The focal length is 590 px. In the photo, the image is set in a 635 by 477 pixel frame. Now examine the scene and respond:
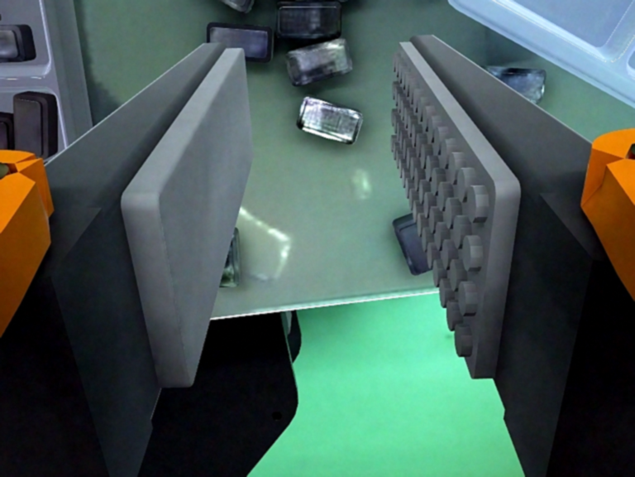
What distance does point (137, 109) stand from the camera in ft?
0.214

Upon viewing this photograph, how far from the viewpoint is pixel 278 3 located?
23.9 cm

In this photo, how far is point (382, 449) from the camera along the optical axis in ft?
3.966

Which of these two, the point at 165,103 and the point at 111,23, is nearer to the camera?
the point at 165,103

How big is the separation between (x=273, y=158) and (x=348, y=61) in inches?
2.22

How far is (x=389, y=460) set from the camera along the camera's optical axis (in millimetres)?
1219

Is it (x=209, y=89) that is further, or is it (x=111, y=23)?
(x=111, y=23)

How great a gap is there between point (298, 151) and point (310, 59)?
44 millimetres

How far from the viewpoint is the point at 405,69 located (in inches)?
3.46

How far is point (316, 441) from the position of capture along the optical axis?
3.946 ft

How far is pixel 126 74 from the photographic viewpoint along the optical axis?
26.0cm

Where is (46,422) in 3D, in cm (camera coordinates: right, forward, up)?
(-1.8, 3.8, -1.2)

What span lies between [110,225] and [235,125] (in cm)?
4.7

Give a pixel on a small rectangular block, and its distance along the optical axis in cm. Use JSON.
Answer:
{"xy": [341, 129], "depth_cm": 25.5}

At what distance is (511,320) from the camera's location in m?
0.049

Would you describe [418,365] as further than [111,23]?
Yes

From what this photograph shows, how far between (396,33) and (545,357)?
23.4cm

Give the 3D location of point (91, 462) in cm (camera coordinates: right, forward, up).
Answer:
(-1.6, 4.1, -1.6)
